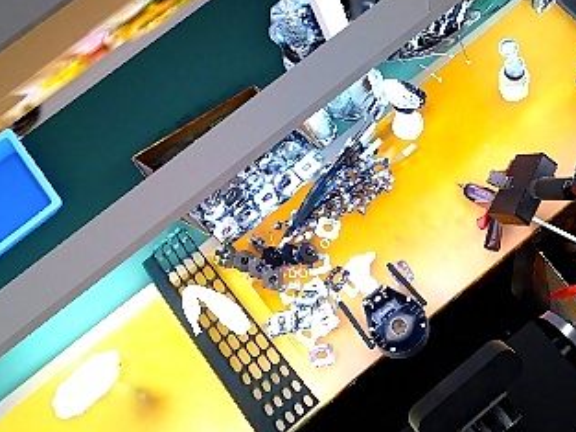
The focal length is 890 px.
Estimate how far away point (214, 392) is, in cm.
183.6
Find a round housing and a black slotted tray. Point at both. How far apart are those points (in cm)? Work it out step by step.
Round housing: pixel (385, 317), depth ≈ 182.7 cm
Black slotted tray: pixel (234, 383), depth ≈ 183.3 cm
Offset across the image ≈ 33.8 cm
Depth offset = 183.3 - 182.7 = 0.6 cm
Straight-line distance = sqrt(offset across the image^2 + depth offset^2) = sqrt(33.8^2 + 0.6^2) = 33.8 cm
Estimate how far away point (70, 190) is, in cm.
208.3
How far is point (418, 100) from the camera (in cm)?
186.6
